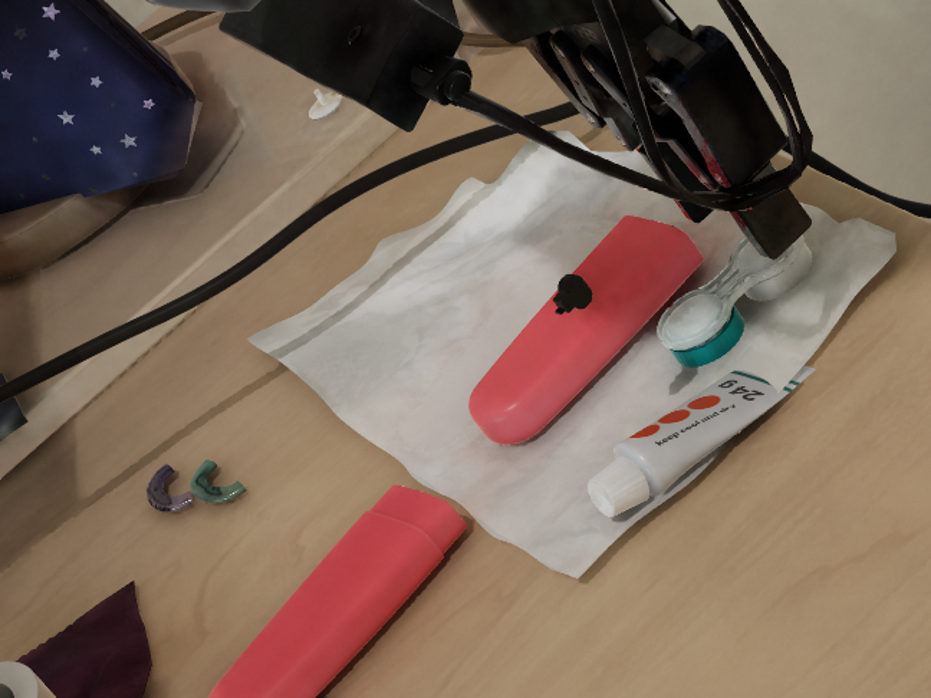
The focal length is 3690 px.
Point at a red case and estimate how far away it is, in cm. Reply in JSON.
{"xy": [553, 364], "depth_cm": 138.2}
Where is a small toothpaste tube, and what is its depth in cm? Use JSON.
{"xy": [680, 451], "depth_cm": 130.9}
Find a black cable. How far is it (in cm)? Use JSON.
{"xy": [76, 359], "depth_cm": 144.3}
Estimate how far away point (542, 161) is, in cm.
151.9
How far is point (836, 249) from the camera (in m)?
1.373
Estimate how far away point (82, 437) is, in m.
1.570
